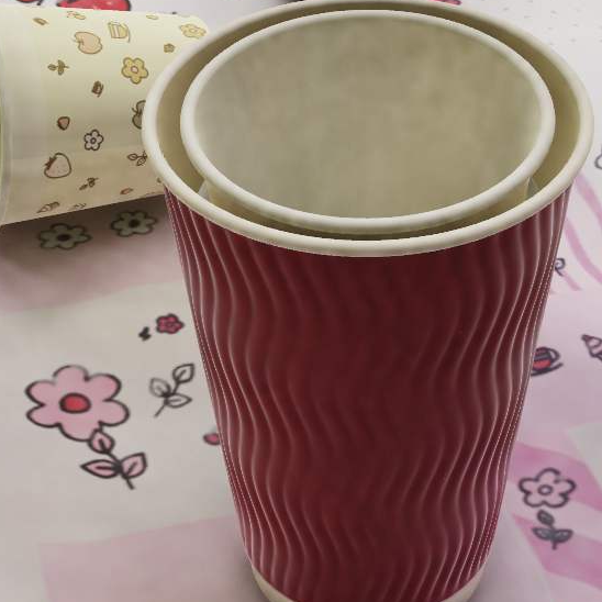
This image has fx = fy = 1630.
- Range to pixel [327, 302]? I need it in centimeters. Round it.
- Roughly 30 centimeters.
- I'd like to know the distance between pixel [17, 416] and pixel [88, 379]. I need it in centimeters. Round it.
- Roughly 3 centimeters.
- Find the distance between pixel [527, 148] and the camera. I need it in centimeters. Round it.
- Roughly 32 centimeters.
- Can you tell how far pixel [491, 17] is from the camera? I need it in centimeters. Round it.
- Roughly 34 centimeters.
- Straight-line distance, pixel [91, 597] to pixel [327, 302]? I need it in centimeters. Round it.
- Roughly 12 centimeters.
- If I'm looking through this camera, how far away is pixel [88, 379]? I need it in centimeters. Round it.
- Roughly 45 centimeters.
